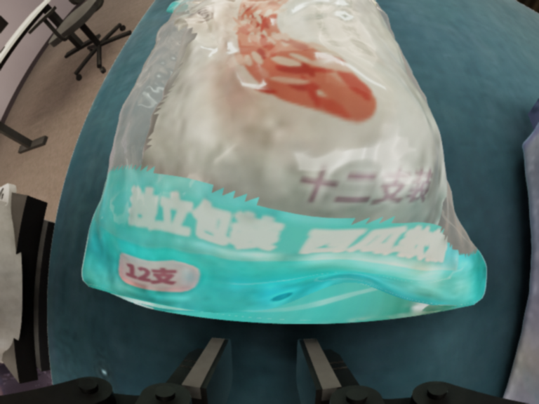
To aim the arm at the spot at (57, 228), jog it 162 mm left and 49 mm up.
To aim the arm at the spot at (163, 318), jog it 53 mm left and 5 mm up.
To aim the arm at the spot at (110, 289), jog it 65 mm left and 25 mm up.
